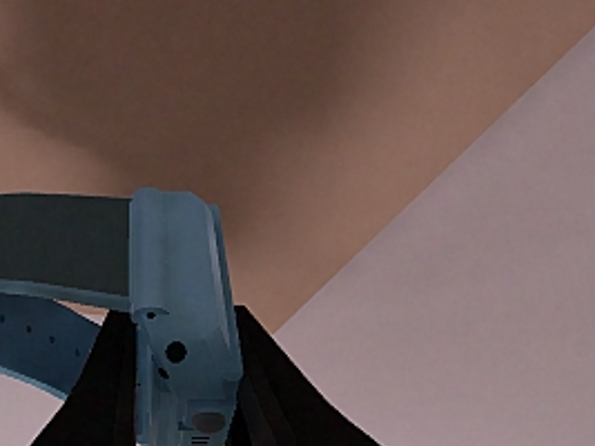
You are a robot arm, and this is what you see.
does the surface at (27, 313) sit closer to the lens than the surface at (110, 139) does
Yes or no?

yes

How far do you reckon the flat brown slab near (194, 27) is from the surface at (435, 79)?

74 mm

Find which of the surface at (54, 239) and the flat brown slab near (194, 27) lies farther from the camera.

the flat brown slab near (194, 27)

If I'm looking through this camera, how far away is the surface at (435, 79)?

173 mm

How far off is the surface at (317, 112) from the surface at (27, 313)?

103 mm

